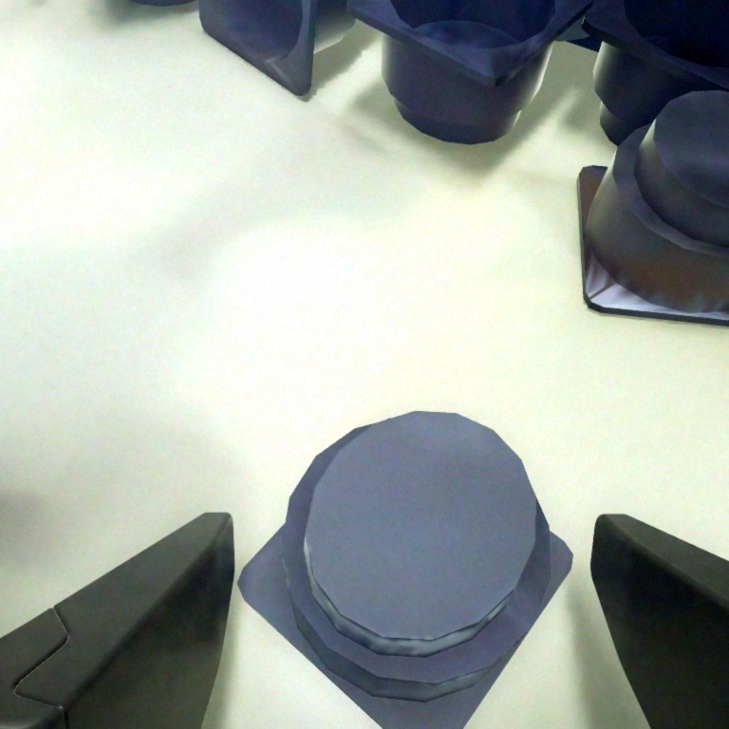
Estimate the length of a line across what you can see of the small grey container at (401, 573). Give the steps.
Real size ≈ 4.7 cm
Edge pixels: (330, 679), (497, 433)
Apparent size = √((497 − 330)² + (679 − 433)²) = 297 px
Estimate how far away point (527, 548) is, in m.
0.10
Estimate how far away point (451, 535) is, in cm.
9.7
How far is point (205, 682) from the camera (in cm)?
9.0
